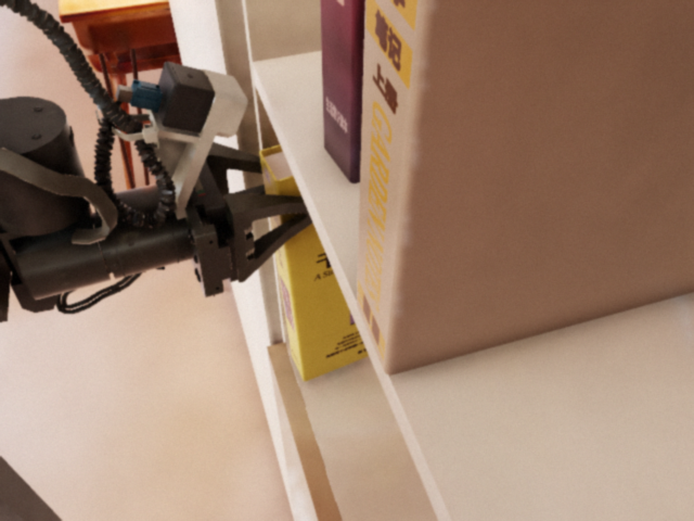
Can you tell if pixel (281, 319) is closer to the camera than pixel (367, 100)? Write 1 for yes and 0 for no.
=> 0
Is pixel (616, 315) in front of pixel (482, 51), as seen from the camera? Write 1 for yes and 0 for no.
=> 0
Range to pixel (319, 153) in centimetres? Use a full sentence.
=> In camera coordinates, pixel (319, 153) has a depth of 35.6 cm.
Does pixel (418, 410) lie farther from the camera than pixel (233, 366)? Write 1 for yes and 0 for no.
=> 0
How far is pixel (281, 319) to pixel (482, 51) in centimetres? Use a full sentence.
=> Pixel (281, 319) and pixel (482, 51) are 52.7 cm apart.
